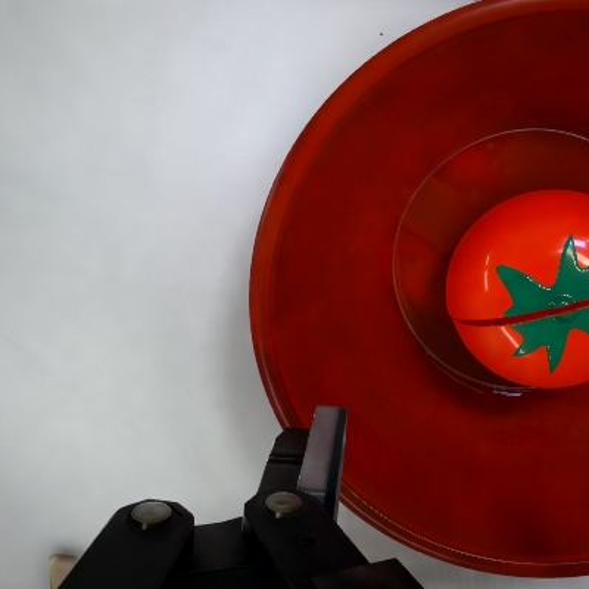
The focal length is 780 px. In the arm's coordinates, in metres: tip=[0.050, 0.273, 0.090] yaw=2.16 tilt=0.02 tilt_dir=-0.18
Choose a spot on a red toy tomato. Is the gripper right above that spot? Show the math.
Red toy tomato: pixel (510, 256)
Where the gripper would land: (478, 350)
Error right in the picture ~ 0.004 m
Error up in the picture ~ 0.030 m
Picture right, in the arm's axes = (cos(yaw), sin(yaw)) = (cos(2.16), sin(2.16)) = (-0.556, 0.831)
Picture up, in the arm's axes = (-sin(yaw), cos(yaw)) = (-0.831, -0.556)
Move = error right * picture right + error up * picture up = 0.004 * (-0.556, 0.831) + 0.030 * (-0.831, -0.556) = (-0.027, -0.013) m
Goal = tip + move = (0.050, 0.273) + (-0.027, -0.013) = (0.023, 0.260) m
Distance to move = sqrt((-0.027)**2 + (-0.013)**2) = 0.030 m
Lined up (within 0.02 m)? 0.030 >= 0.02, so no
